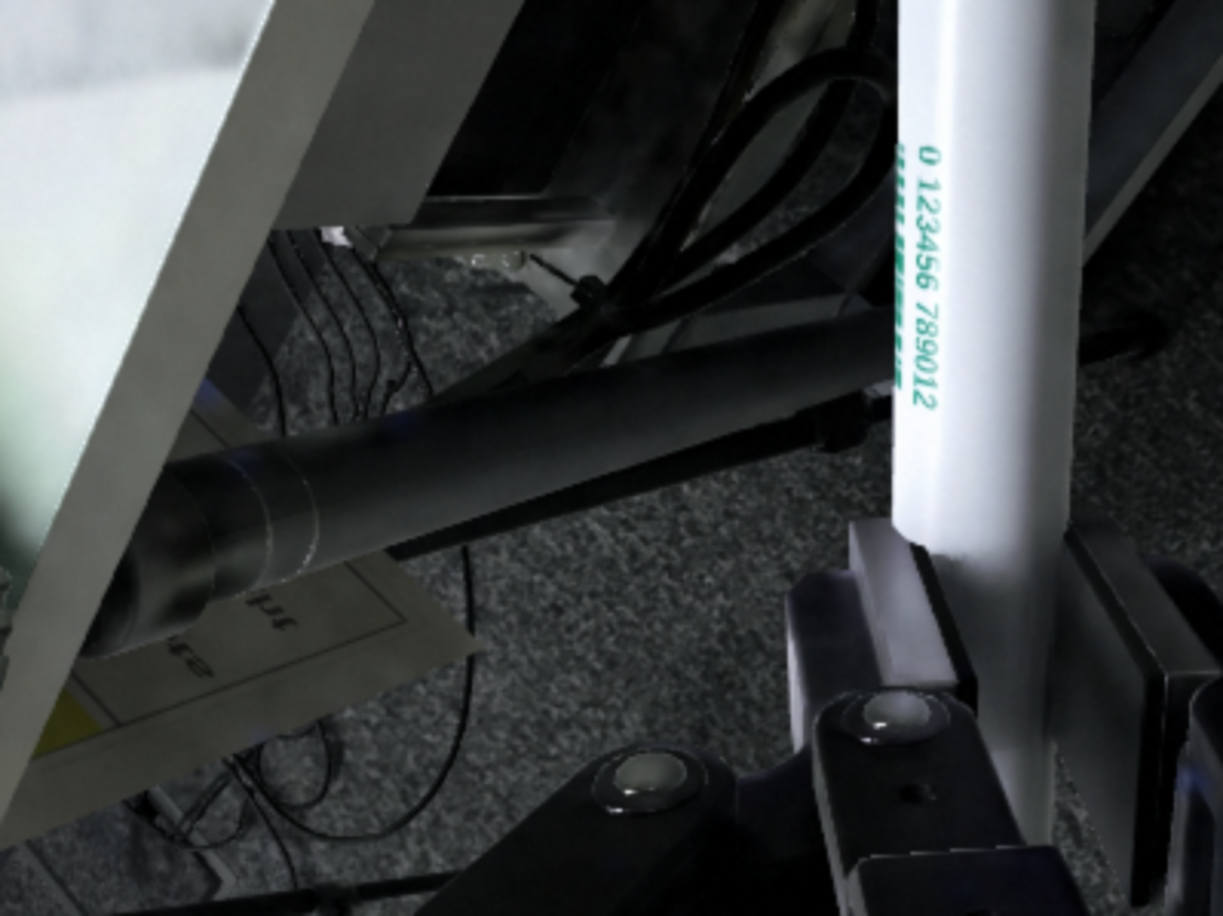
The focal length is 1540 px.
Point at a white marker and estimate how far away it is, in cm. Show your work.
Location: (957, 369)
Endpoints: (895, 361), (1075, 363)
Apparent size = √((1075 − 895)² + (363 − 361)²) = 180 px
True size ≈ 1.6 cm
Distance = focal length × true size ÷ apparent size = 1540 × 1.6 ÷ 180 = 13.7 cm
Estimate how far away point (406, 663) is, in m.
0.537
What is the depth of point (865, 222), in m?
0.943
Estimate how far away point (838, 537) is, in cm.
105.6
